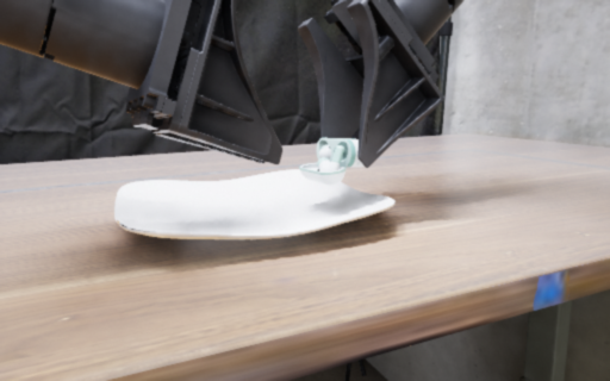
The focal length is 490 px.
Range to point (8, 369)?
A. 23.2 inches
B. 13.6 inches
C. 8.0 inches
C
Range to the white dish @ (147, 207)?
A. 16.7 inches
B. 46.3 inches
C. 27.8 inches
A
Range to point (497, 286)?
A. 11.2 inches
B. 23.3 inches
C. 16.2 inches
A
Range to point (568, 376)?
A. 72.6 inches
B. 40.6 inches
B
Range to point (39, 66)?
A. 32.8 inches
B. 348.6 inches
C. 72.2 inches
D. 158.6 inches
A
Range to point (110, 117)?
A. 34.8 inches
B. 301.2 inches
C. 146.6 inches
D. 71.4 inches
A
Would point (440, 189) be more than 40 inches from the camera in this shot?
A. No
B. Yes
A
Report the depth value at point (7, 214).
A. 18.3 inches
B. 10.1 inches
A
